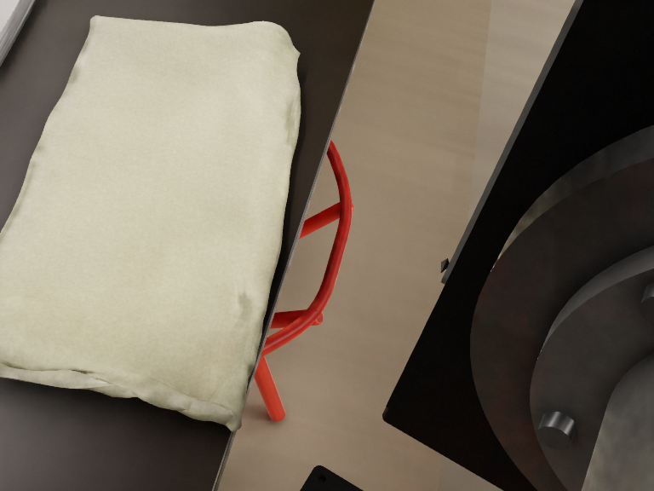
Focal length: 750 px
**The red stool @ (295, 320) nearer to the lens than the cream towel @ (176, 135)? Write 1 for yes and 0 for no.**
0

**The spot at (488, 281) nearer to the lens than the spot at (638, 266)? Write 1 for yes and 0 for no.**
0

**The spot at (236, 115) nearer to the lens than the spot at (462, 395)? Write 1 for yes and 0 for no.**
0

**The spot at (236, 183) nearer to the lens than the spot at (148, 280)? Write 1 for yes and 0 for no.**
0

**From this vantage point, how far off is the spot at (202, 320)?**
approx. 46.0 cm

